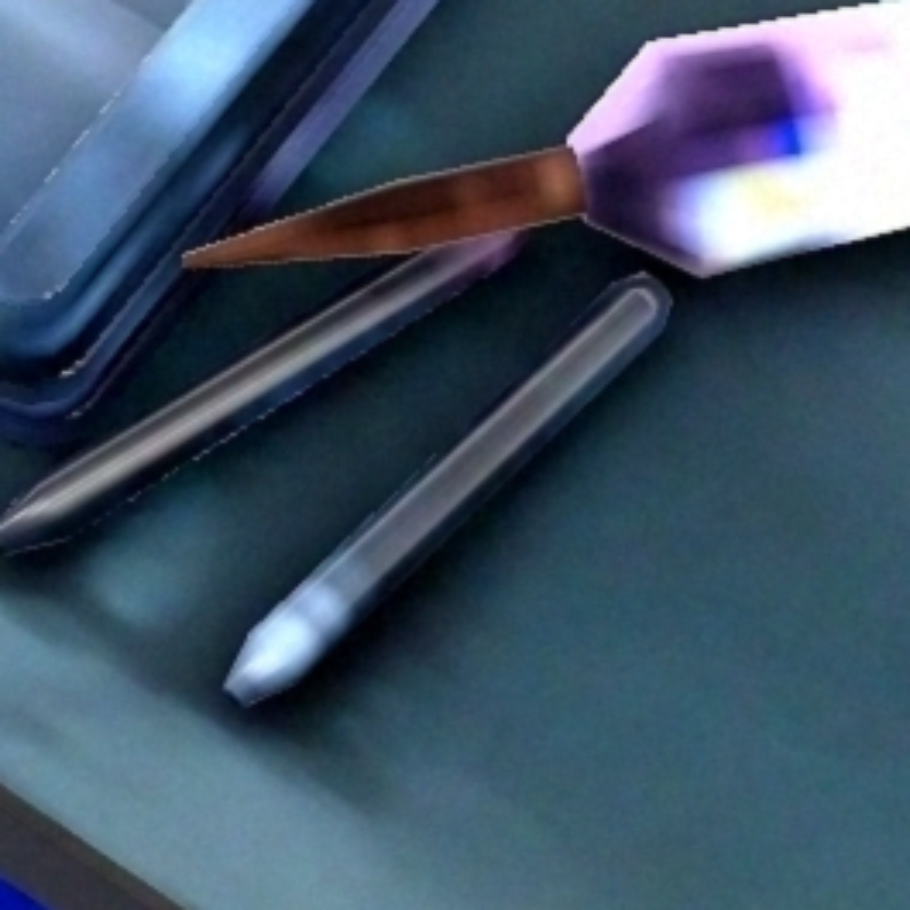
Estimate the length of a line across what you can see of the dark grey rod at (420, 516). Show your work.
True size ≈ 8.5 cm
Edge pixels: (230, 700), (662, 282)
Size in pixels = √((662 - 230)² + (700 - 282)²) = 601 px
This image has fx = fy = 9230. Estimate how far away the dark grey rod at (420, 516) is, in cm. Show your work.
Distance from the camera = focal length × true size / size in pixels = 9230 × 8.5 / 601 = 130.5 cm
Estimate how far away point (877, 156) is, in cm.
124.3
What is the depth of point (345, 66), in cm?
128.6
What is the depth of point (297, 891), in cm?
123.5
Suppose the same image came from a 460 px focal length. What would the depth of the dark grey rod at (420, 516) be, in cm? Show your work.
Distance from the camera = focal length × true size / size in pixels = 460 × 8.5 / 601 = 6.5 cm
